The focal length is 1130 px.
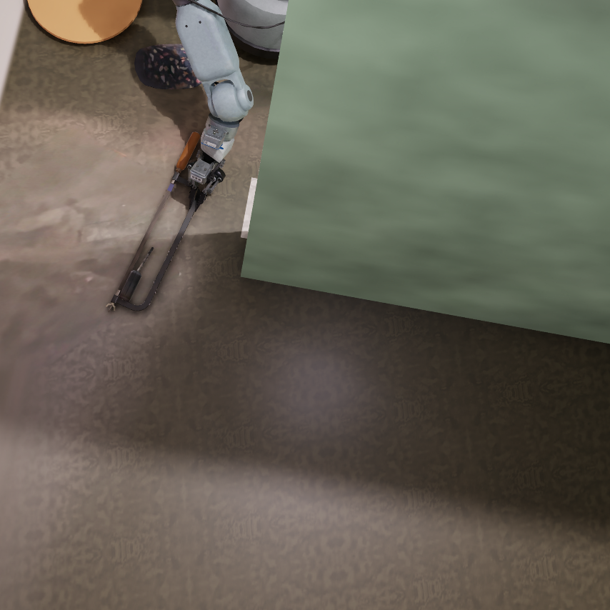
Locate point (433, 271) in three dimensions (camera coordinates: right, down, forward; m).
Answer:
(0.281, -0.074, 2.472)

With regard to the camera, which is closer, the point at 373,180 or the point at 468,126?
the point at 468,126

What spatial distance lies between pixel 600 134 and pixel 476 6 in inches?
15.35

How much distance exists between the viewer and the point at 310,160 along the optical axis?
198.4 cm

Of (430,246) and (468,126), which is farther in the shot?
(430,246)

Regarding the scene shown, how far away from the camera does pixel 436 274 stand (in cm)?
249.4

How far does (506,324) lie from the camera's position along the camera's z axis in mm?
2786

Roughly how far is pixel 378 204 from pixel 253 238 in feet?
1.329

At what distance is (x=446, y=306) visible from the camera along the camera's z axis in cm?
271.4

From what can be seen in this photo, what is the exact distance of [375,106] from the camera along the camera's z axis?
174.0 cm

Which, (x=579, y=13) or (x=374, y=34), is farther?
(x=374, y=34)

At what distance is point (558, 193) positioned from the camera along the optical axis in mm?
1952

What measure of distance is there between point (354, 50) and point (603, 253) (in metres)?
0.846

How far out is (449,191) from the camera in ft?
6.638

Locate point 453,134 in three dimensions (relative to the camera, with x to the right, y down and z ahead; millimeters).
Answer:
(235, -270, 1793)

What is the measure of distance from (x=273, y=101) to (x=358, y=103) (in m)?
0.137

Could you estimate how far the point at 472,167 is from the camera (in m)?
1.905
